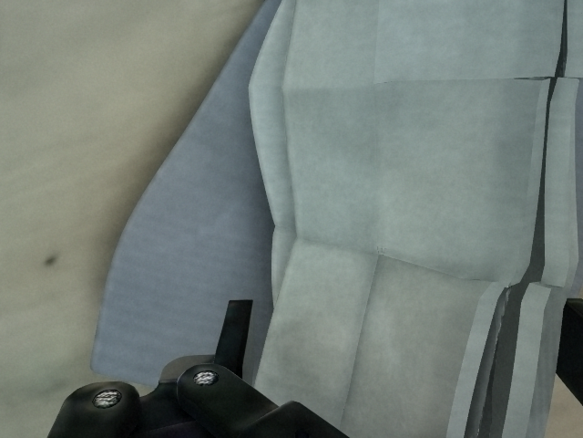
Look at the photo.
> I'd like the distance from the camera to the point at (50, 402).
250 millimeters.
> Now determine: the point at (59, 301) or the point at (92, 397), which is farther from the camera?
The point at (59, 301).
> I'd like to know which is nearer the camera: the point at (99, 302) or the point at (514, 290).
The point at (514, 290).
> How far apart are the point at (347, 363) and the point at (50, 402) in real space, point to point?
164 millimeters.
